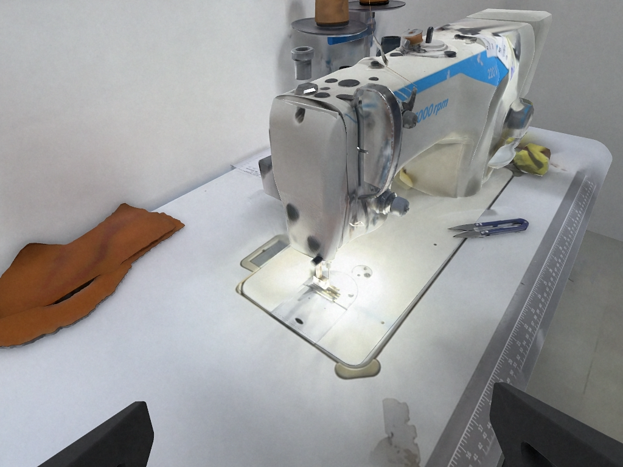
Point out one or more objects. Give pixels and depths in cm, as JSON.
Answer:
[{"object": "dark blue thread snips", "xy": [516, 228], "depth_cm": 46.0}, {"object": "yellow cloth", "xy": [538, 165], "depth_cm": 57.1}, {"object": "slide plate", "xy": [298, 311], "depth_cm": 37.7}, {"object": "orange fabric", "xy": [63, 269], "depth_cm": 42.2}]

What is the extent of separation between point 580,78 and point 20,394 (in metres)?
1.794

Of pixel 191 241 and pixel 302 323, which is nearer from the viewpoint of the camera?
pixel 302 323

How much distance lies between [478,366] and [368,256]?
0.172 meters

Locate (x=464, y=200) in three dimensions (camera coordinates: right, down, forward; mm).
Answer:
(230, -50, 525)

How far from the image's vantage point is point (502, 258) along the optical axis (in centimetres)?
42.7

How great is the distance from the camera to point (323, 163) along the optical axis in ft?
0.873

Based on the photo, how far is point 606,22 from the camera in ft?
3.961

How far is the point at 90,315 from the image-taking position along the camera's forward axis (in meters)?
0.387

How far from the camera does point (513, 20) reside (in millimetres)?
485

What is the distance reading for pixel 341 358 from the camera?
33.2 cm

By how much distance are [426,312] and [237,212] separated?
11.99 inches

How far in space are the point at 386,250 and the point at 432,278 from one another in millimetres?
66

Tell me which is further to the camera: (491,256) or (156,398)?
(491,256)

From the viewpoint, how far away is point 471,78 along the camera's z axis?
36.4 cm

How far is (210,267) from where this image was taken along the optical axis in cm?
43.8

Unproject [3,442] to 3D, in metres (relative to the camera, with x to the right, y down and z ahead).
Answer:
(-0.254, 0.172, 0.288)
